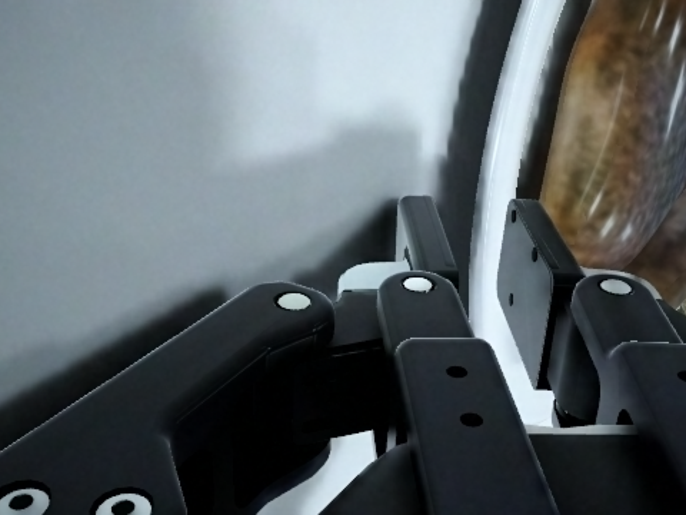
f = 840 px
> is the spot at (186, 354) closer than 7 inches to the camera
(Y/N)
Y.
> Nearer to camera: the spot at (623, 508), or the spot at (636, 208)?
spot at (623, 508)
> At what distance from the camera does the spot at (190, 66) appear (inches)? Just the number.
4.4
